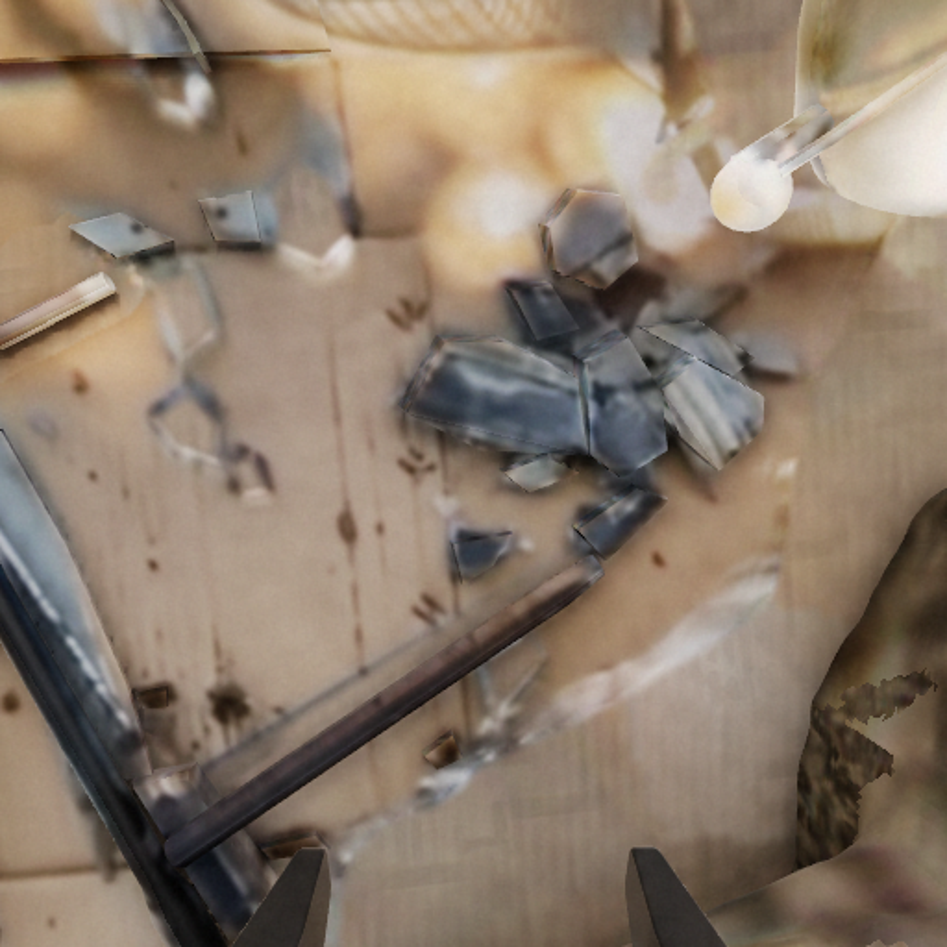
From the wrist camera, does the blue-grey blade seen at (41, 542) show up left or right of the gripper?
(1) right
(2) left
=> (2) left
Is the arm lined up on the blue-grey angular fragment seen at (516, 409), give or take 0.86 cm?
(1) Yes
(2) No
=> (2) No
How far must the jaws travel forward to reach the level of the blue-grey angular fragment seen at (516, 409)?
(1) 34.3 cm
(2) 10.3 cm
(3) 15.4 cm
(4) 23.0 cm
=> (4) 23.0 cm
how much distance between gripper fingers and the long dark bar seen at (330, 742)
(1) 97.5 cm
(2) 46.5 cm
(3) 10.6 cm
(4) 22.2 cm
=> (4) 22.2 cm
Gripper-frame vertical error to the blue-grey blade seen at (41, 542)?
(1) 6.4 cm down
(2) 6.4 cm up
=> (1) 6.4 cm down
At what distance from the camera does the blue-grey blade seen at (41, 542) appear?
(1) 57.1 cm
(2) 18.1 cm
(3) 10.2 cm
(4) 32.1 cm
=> (4) 32.1 cm
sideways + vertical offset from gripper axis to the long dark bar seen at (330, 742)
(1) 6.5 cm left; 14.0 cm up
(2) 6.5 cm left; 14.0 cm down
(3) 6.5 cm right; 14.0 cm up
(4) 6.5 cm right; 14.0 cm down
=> (2) 6.5 cm left; 14.0 cm down
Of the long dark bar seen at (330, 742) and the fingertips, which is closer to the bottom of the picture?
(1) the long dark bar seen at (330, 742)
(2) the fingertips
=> (2) the fingertips
